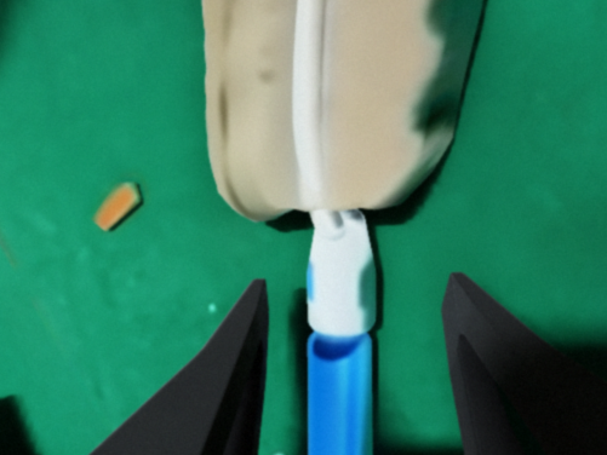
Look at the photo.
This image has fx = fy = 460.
Tell me how far into the scene the small orange scrap near (116, 203) sits, measured from the camera.
[a] 8.9in [b] 5.4in
b
Distance of the blue handled brush near (344, 40) from camera < 7in?
[a] Yes [b] No
a
Find the distance between point (337, 356) and the camera.
[a] 10.0in [b] 5.2in [c] 2.7in
b
Not the pixel distance, the real one: how far is point (337, 356) from the small orange scrap near (116, 203)?
[a] 1.6in [b] 3.1in
b
